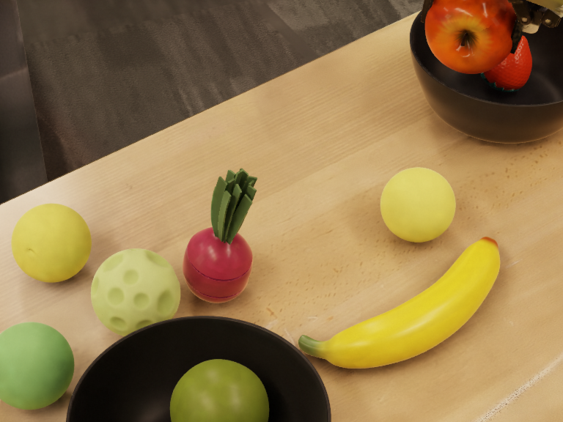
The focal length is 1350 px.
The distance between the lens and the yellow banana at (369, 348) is 95.7 cm.
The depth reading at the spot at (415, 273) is 105.1 cm.
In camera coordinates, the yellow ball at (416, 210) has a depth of 103.6 cm.
